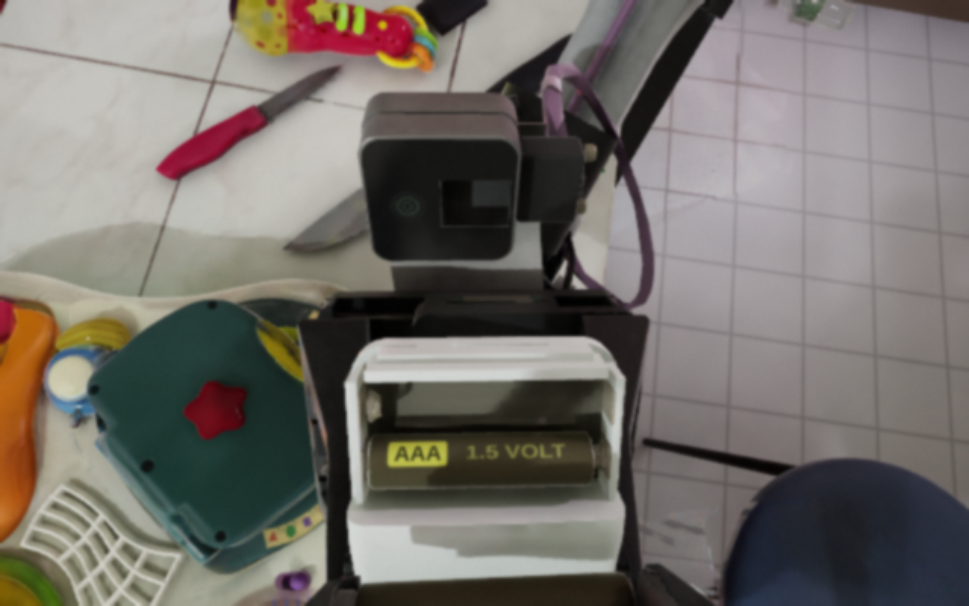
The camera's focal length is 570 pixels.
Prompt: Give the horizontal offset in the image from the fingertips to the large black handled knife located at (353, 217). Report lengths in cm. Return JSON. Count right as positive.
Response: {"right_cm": -9.5}

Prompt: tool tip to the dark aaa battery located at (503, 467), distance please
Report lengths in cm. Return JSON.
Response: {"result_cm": 2.3}

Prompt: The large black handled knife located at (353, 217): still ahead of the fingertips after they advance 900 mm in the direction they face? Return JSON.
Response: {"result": false}

